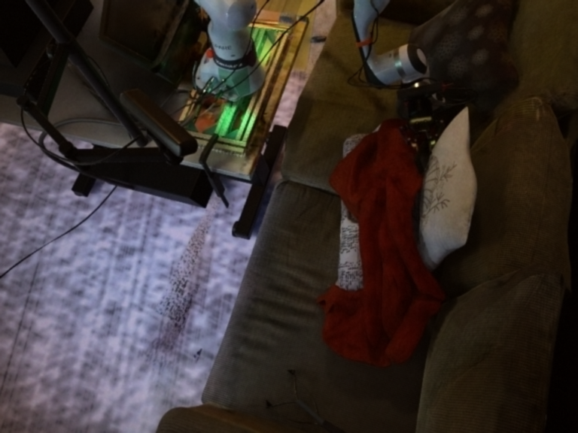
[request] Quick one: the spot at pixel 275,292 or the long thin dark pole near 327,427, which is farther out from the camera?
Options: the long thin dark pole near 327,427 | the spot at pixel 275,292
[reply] the spot at pixel 275,292
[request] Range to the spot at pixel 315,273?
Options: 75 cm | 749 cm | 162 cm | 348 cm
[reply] 162 cm
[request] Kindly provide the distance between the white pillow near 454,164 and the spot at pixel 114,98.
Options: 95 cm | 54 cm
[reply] 95 cm
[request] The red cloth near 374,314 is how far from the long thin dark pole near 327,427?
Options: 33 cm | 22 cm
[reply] 33 cm
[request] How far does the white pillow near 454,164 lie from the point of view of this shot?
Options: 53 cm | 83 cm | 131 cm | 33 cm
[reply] 131 cm
